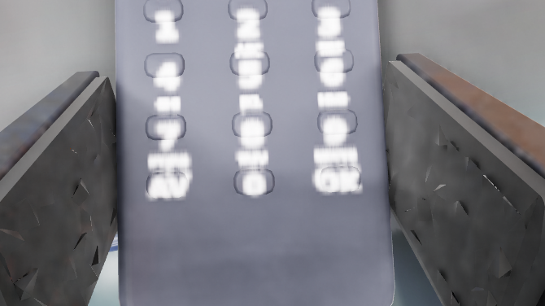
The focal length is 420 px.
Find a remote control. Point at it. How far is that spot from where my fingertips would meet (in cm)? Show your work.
Where the fingertips would meet: pixel (249, 129), depth ≈ 7.9 cm
Remote control: pixel (198, 96), depth ≈ 7.3 cm
Forward = object depth - fingertip depth = 7.3 - 7.9 = -0.6 cm
Right of the fingertips ≈ -0.9 cm
Down from the fingertips ≈ -0.5 cm
Straight-line distance = sqrt(forward^2 + right^2 + down^2) = sqrt((-0.6)^2 + (-0.9)^2 + (-0.5)^2) = 1.2 cm
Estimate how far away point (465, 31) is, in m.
0.091
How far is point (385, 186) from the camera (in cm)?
7.3
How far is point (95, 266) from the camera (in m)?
0.062
